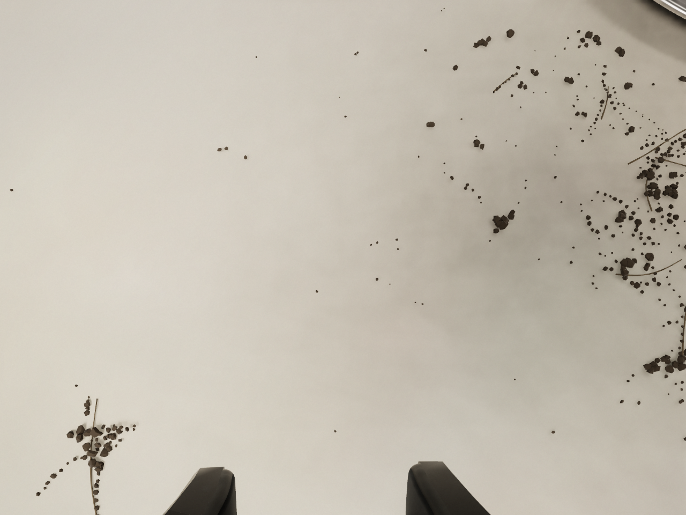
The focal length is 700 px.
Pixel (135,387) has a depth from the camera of 9 inches.
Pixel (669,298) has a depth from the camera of 9 inches.
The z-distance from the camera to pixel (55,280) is 9 inches.
